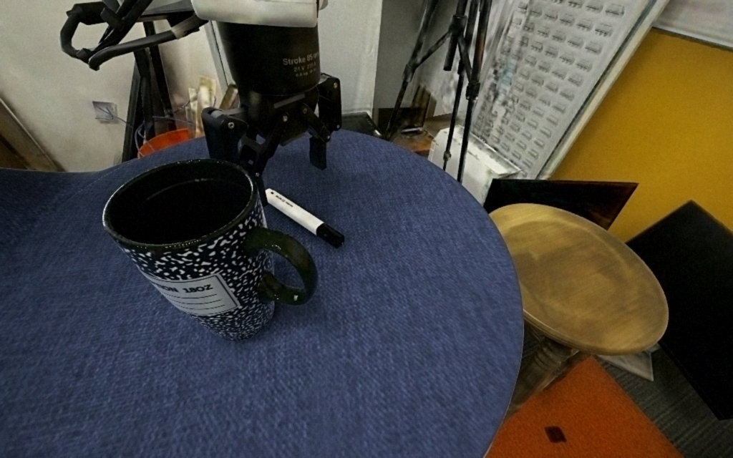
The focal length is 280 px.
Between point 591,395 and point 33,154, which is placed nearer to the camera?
point 591,395

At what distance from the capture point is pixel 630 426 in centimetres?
90.1

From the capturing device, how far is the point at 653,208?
43.02 inches

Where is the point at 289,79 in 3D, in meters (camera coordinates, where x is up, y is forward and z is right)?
(0.116, 0.220, -0.059)

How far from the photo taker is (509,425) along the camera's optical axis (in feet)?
2.88

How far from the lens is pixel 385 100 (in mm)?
2026

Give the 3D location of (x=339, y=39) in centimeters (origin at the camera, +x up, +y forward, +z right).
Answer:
(69.1, 103.5, -9.8)

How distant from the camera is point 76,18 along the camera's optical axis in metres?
0.19

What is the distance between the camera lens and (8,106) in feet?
3.41

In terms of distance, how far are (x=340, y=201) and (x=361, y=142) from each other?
0.18 meters

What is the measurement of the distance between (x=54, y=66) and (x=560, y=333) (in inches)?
67.04

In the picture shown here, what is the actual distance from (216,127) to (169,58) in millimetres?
1268

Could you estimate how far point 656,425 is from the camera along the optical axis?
90.8 cm

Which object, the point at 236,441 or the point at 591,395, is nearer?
the point at 236,441

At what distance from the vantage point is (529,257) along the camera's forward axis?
568 millimetres

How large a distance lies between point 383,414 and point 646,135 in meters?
1.41

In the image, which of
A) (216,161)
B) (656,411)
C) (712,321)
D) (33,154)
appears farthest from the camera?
(33,154)
